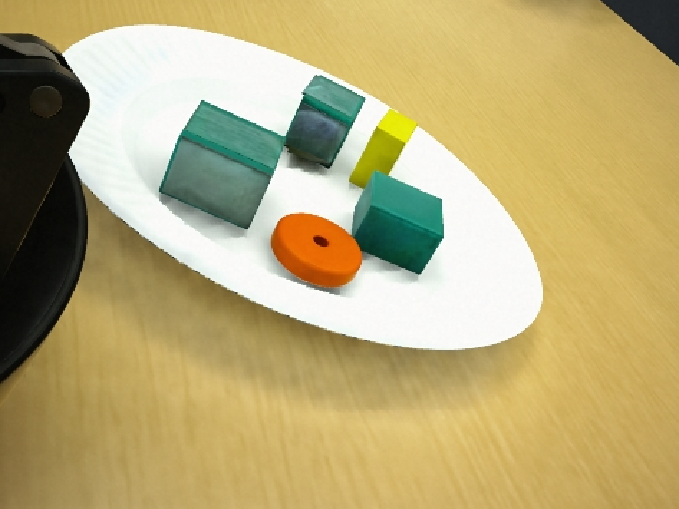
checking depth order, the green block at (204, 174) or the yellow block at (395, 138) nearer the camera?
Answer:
green block
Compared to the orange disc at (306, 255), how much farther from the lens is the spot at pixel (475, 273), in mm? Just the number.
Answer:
50
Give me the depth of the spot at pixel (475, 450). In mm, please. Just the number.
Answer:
288
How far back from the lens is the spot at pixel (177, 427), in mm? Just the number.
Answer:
240
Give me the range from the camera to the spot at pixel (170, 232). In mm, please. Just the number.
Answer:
277
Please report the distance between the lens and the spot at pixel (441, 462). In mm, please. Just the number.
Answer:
276
